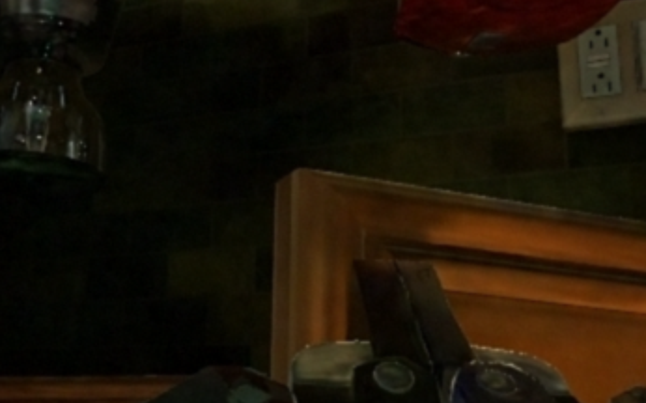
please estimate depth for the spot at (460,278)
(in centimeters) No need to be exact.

19 cm

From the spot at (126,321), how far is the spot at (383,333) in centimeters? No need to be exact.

91 cm

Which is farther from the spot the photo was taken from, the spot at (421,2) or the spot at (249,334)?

The spot at (249,334)

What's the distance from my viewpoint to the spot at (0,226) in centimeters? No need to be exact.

109 cm

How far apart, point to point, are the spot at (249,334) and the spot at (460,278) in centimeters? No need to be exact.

79 cm

